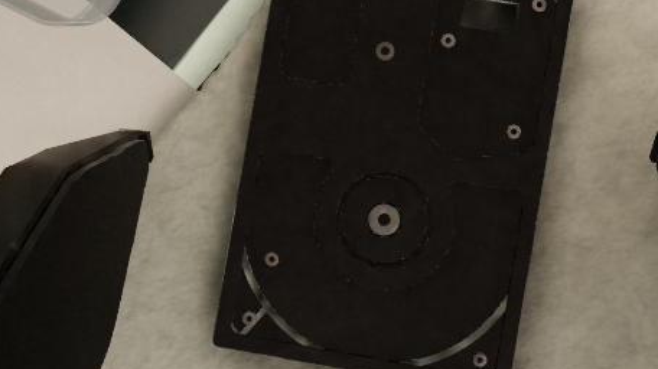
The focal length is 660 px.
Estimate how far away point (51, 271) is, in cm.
7.1
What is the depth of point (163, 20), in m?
0.175
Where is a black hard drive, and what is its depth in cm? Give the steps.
Location: (325, 214)
Edges: (247, 140), (542, 189)
Size in pixels = √((542 - 247)² + (189 - 140)²) = 299 px
True size ≈ 6.9 cm
Distance from the camera = focal length · true size / size in pixels = 660 · 6.9 / 299 = 15.2 cm
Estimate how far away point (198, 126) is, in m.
0.165
